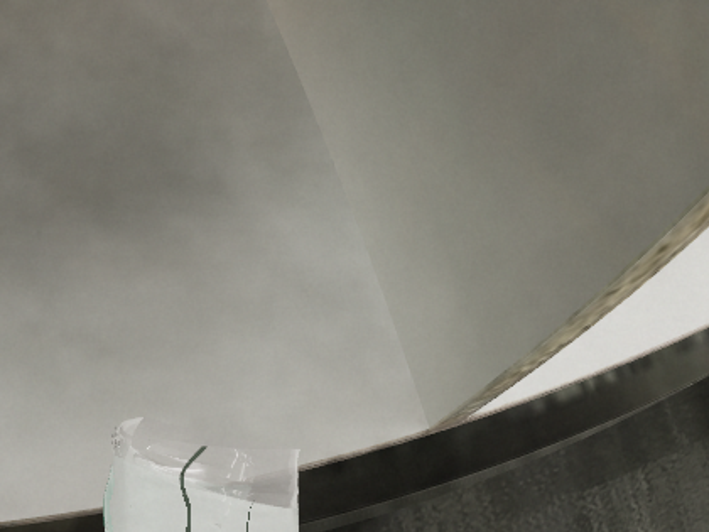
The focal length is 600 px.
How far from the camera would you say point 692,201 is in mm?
70

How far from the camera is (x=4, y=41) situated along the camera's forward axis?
0.229 metres

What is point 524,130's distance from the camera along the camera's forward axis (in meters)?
0.103

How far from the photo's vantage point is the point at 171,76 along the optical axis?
0.755ft

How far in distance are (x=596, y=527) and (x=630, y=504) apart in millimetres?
60

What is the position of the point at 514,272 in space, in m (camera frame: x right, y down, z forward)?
(0.032, 0.001, 0.118)

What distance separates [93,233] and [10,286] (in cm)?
3.5

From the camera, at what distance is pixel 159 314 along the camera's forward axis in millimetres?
183

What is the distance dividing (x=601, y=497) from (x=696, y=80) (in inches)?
29.01

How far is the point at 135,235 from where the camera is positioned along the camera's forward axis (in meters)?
0.195

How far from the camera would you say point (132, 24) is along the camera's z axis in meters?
0.242

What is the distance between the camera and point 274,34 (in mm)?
250

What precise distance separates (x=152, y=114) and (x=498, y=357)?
16.3cm

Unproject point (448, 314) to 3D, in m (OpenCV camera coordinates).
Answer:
(0.024, 0.012, 0.153)

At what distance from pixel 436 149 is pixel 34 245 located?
140mm

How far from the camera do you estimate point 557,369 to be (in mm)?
197

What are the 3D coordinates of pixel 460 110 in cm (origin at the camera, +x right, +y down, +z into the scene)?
(2.3, -3.3, 12.3)
